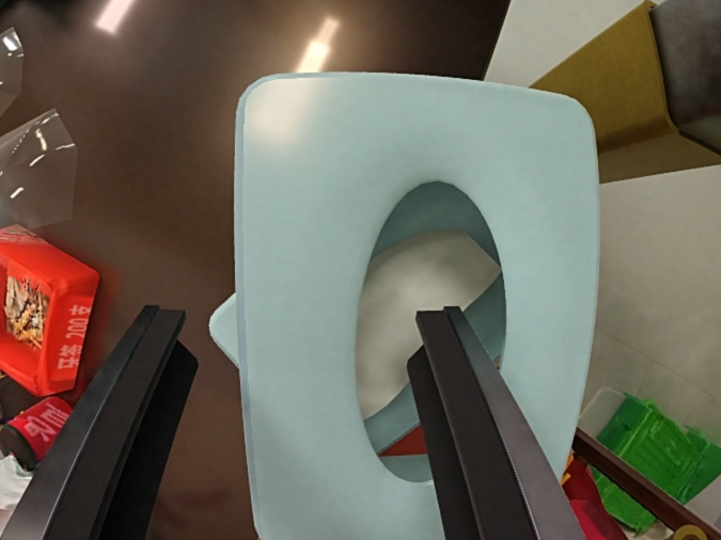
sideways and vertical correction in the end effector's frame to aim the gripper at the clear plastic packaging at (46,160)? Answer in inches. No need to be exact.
left: 8in, up: 1in
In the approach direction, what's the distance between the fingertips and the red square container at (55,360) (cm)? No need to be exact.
8cm
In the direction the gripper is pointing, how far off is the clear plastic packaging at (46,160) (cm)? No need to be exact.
16cm
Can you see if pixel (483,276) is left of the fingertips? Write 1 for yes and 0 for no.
0
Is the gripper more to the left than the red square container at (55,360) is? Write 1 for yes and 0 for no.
0
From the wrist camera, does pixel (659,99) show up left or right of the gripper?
right
